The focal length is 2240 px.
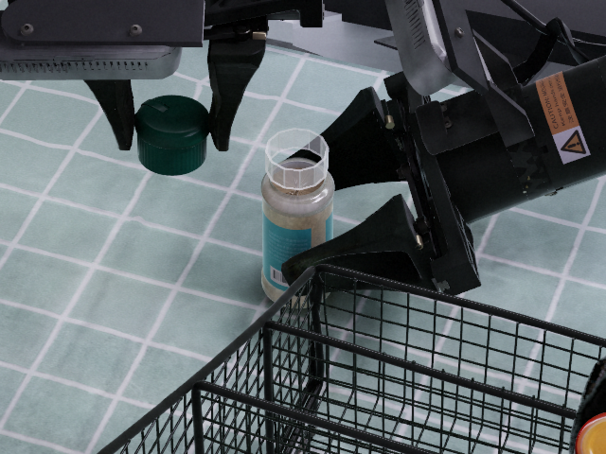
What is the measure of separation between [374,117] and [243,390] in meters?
0.15

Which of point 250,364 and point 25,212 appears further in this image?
point 25,212

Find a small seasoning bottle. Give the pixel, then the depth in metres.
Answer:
(300, 201), 1.107 metres

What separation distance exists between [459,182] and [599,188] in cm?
15.0

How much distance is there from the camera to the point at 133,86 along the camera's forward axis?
128.1 cm

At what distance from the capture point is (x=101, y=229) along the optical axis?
3.936 ft

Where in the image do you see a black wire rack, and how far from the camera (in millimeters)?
[317,284], 1021 millimeters

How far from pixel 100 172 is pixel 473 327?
23.0cm

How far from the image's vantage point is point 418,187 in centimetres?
112.2

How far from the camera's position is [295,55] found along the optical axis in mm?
1300

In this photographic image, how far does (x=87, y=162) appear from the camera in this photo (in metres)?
1.24

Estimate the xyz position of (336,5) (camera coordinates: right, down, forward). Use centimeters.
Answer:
(2.0, -12.9, 129.9)

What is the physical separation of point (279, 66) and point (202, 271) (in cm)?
16.8

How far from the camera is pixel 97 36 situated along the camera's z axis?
0.93 metres

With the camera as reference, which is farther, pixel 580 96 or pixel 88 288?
pixel 88 288

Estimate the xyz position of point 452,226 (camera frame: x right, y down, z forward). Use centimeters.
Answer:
(7.2, 0.0, 108.2)

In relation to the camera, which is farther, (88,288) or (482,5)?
(482,5)

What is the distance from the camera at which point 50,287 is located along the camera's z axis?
3.838 ft

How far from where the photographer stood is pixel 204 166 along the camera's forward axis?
4.048 feet
